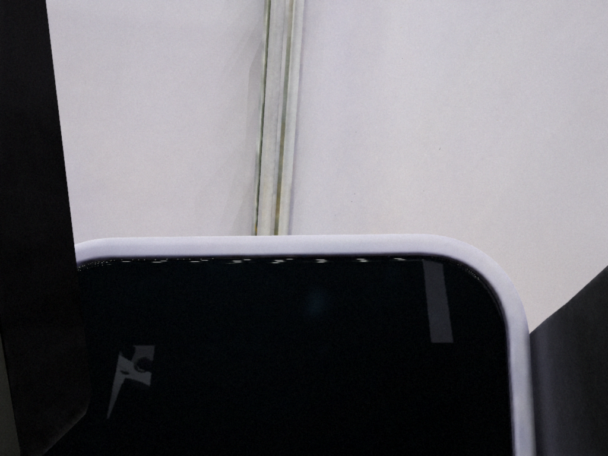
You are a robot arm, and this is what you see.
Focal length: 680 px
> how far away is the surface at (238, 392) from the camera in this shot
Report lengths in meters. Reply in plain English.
The surface at (238, 392) sits 0.096 meters from the camera.
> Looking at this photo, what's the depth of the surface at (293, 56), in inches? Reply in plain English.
The estimated depth of the surface at (293, 56) from the camera is 24.5 inches.
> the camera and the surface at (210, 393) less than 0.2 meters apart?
yep
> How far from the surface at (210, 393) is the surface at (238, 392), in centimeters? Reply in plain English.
The estimated distance from the surface at (210, 393) to the surface at (238, 392) is 0.4 centimeters.
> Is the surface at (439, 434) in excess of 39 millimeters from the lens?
yep
